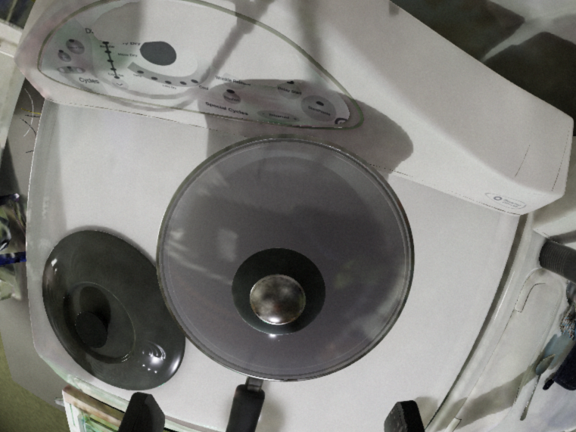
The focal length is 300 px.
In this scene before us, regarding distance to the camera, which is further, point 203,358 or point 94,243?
point 203,358

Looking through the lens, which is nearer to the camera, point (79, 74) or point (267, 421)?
point (79, 74)

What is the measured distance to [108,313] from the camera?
12.72 inches

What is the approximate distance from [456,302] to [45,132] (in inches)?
23.54

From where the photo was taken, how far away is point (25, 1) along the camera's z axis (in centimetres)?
80.1

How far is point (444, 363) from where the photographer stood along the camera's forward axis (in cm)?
34.9

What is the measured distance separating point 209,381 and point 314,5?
42.6 cm

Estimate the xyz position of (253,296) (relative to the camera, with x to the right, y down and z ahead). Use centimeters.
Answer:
(-1.8, 4.3, 15.5)

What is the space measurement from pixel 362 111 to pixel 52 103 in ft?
1.305

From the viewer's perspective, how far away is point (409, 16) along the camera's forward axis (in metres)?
0.194

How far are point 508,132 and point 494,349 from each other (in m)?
0.312

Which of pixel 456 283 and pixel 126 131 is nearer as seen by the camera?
pixel 126 131

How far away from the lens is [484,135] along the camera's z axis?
0.234 m

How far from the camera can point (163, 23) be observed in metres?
0.179

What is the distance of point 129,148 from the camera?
1.030 ft

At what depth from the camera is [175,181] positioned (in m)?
0.319

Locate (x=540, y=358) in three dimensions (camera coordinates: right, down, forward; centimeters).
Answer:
(43.7, 24.8, 34.7)
